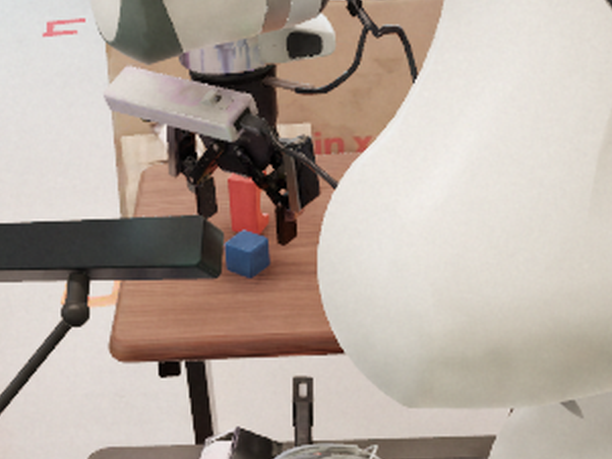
Question: Along the viewing direction, how far away is the blue block at (238, 256) (mm)?
Answer: 1056 millimeters

Question: distance camera pixel (356, 25)
Measure in mm.
Answer: 1261 millimeters

Question: Tell me which of pixel (332, 116) and pixel (202, 70) sits nearer to the lens.
Answer: pixel (202, 70)

